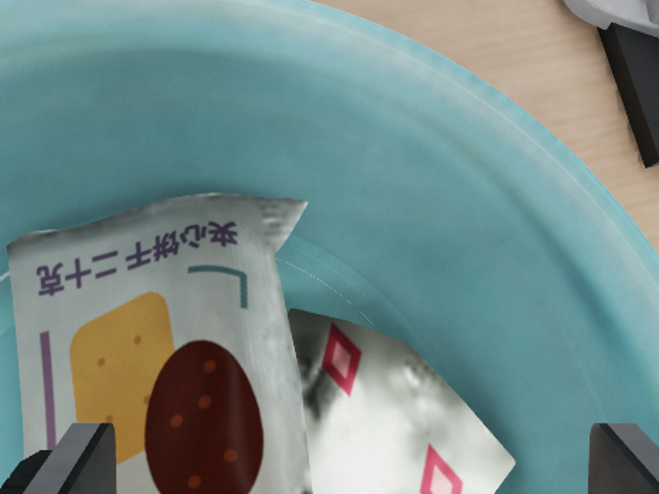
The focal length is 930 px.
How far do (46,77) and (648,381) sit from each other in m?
0.141

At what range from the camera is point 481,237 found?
0.214m

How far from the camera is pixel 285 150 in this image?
226 millimetres

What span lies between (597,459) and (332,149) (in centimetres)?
9.2

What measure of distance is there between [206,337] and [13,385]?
63 mm

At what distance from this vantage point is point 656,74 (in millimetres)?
283

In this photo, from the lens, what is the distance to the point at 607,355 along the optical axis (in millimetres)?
201

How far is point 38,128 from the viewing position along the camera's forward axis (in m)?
0.213

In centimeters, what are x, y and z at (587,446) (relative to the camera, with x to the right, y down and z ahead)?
(5.8, 4.5, 21.6)

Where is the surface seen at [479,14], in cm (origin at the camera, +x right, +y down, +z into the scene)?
(4.8, -7.4, 29.3)

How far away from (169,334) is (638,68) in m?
0.161

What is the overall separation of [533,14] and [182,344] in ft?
0.504

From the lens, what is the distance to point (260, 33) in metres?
0.190

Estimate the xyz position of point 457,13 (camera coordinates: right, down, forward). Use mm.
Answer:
(41, -75, 292)

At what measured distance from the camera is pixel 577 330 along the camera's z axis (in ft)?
0.675

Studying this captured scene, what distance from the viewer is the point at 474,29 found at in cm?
29.2

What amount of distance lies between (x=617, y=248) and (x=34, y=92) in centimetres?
12.8

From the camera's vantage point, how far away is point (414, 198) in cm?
22.0
